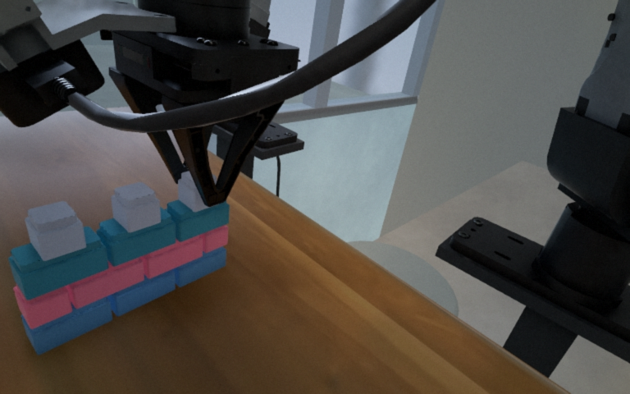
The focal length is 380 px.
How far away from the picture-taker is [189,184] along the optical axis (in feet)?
0.80

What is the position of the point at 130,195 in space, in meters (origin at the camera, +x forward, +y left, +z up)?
(0.215, 0.105, 0.001)

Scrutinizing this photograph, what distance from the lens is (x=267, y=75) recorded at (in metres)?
0.19

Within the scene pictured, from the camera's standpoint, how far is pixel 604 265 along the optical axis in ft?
0.92

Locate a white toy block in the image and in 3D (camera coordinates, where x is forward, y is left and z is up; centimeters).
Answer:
(130, 202), at (21.1, 10.4, -0.3)

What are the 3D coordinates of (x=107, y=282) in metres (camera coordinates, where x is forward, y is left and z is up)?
(0.222, 0.122, -0.050)

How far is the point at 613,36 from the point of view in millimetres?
235

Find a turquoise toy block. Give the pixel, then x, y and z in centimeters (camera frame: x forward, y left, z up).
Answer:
(33, 281), at (18.8, 14.0, -4.2)

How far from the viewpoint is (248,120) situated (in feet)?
0.75

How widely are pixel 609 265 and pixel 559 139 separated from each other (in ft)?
0.33

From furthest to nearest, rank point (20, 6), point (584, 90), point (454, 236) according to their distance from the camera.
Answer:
point (454, 236), point (584, 90), point (20, 6)

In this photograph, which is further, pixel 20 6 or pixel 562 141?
pixel 562 141

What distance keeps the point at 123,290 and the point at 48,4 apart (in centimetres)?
15.9

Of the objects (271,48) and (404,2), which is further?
(271,48)

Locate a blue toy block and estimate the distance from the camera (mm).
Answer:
(96,316), 225 mm

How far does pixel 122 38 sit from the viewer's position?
0.19 m

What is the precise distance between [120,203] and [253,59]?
112mm

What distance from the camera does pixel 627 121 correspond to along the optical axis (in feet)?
0.75

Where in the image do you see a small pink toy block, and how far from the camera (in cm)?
[51,309], 20.2 cm

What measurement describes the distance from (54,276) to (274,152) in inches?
13.28

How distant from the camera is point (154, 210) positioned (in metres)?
0.22
